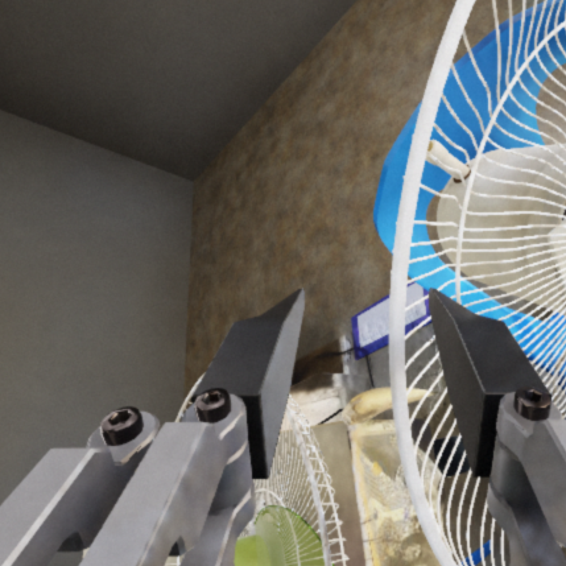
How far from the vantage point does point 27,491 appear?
0.056 metres

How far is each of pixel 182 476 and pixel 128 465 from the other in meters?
0.017

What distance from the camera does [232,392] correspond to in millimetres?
80

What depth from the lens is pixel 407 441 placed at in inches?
5.24

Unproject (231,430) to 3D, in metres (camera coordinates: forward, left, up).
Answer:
(0.071, 0.007, -0.022)

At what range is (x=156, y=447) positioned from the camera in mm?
59

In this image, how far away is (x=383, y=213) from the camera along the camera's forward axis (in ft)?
1.573

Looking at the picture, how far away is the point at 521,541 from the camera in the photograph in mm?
64

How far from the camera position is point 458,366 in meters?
0.090

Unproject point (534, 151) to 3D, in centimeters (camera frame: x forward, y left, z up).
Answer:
(24.1, -16.9, 8.9)

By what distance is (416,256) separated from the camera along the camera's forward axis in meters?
0.501

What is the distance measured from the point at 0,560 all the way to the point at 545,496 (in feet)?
0.205

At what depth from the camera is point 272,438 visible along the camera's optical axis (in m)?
0.091

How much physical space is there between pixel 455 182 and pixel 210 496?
0.933ft

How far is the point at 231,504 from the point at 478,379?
0.159ft

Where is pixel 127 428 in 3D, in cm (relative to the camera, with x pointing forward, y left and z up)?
(7.0, 2.2, -2.1)

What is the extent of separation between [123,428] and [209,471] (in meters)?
0.015
